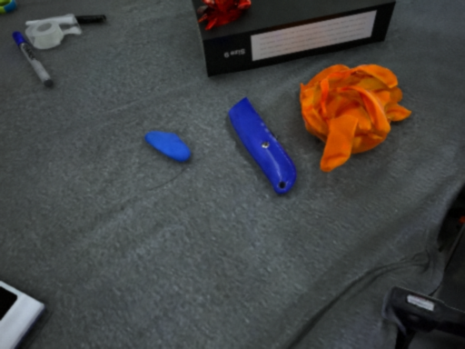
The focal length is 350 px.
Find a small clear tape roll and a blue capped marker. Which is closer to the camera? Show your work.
Small clear tape roll: pixel (49, 26), depth ~ 56.4 cm
Blue capped marker: pixel (40, 68), depth ~ 50.1 cm
Depths: 50.1 < 56.4
Closer: blue capped marker
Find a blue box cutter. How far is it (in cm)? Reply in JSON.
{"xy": [261, 146], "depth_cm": 37.1}
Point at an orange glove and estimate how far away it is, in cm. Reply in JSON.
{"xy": [354, 97], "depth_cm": 38.0}
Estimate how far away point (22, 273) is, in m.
0.325
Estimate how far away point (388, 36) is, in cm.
48.4
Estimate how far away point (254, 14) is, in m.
0.448
